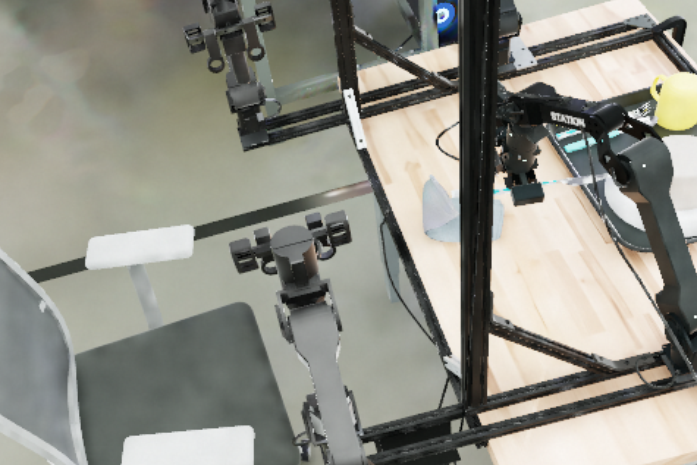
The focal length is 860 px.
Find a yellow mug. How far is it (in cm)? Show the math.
Pixel: (681, 115)
Opposite edges: (677, 73), (677, 130)
Apparent size = 130 − 73 = 57 px
Real size ≈ 11.6 cm
Depth = focal length × real size ÷ apparent size = 860 × 11.6 ÷ 57 = 175.0 cm
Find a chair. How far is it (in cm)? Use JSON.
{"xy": [128, 418], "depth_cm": 200.5}
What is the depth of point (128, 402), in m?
2.034
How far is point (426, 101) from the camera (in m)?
2.056
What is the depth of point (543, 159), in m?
1.864
